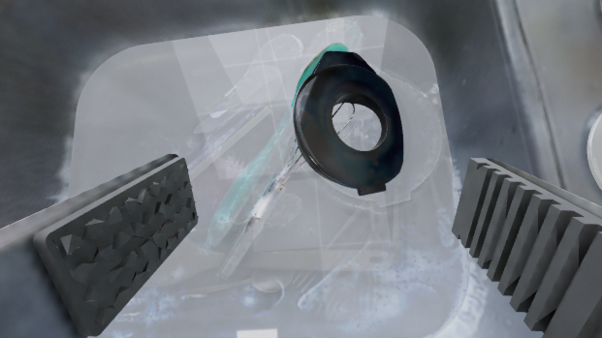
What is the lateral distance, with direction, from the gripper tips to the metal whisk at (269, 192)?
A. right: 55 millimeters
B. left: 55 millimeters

B. left: 55 millimeters

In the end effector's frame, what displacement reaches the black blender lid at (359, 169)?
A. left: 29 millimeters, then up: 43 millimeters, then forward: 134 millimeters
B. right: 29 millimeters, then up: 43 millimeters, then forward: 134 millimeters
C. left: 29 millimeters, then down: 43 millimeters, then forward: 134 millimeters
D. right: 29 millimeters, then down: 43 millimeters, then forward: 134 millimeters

D. right: 29 millimeters, then down: 43 millimeters, then forward: 134 millimeters

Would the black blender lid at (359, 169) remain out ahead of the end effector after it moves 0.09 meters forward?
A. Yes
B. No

A. Yes

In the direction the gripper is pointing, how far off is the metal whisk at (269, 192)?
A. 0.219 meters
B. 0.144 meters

B. 0.144 meters

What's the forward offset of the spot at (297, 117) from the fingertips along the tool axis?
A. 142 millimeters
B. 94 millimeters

A. 142 millimeters

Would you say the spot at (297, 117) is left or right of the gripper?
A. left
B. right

A. left

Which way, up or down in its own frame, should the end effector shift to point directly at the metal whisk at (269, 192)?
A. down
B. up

A. down

